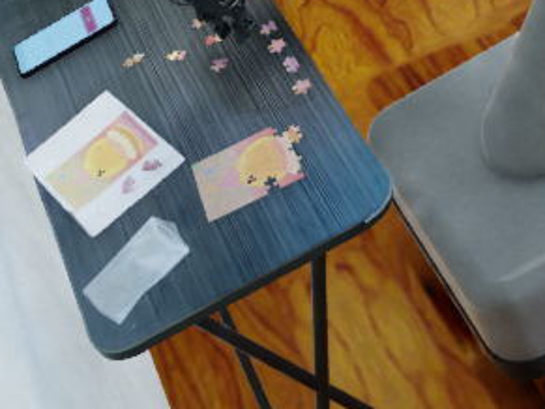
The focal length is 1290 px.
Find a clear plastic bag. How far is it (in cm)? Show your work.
Position in the image: (143, 265)
Edge pixels: (97, 309), (175, 228)
Size in the image = sqrt((175 - 97)^2 + (309 - 228)^2) = 112 px
Real size ≈ 13.4 cm
Depth = focal length * real size / size in the image = 1290 * 13.4 / 112 = 154.3 cm
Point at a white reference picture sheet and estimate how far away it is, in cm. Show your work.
Position in the image: (103, 156)
Edge pixels: (56, 200), (146, 124)
Size in the image = sqrt((146 - 56)^2 + (200 - 124)^2) = 118 px
Real size ≈ 15.2 cm
Depth = focal length * real size / size in the image = 1290 * 15.2 / 118 = 166.2 cm
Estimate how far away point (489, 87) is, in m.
2.05
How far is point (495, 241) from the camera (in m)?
1.88
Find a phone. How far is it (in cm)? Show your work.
Position in the image: (53, 47)
Edge pixels: (17, 64), (113, 7)
Size in the image = sqrt((113 - 17)^2 + (64 - 7)^2) = 112 px
Real size ≈ 16.1 cm
Depth = focal length * real size / size in the image = 1290 * 16.1 / 112 = 185.4 cm
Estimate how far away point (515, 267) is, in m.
1.83
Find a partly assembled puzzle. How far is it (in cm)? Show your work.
Position in the image: (238, 162)
Edge pixels: (200, 195), (290, 150)
Size in the image = sqrt((290 - 200)^2 + (195 - 150)^2) = 101 px
Real size ≈ 11.8 cm
Depth = focal length * real size / size in the image = 1290 * 11.8 / 101 = 150.7 cm
